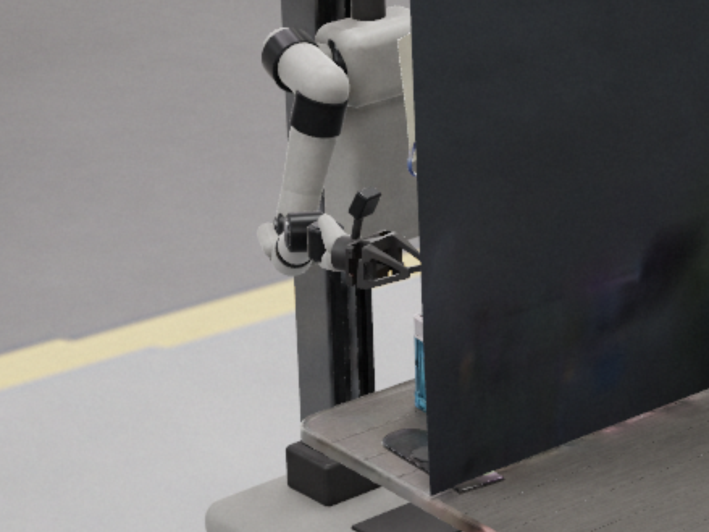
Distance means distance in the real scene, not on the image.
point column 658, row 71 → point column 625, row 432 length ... 1.8 feet
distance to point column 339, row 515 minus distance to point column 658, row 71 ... 3.5 feet
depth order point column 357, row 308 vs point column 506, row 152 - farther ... point column 357, row 308
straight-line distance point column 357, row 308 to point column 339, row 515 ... 1.3 feet
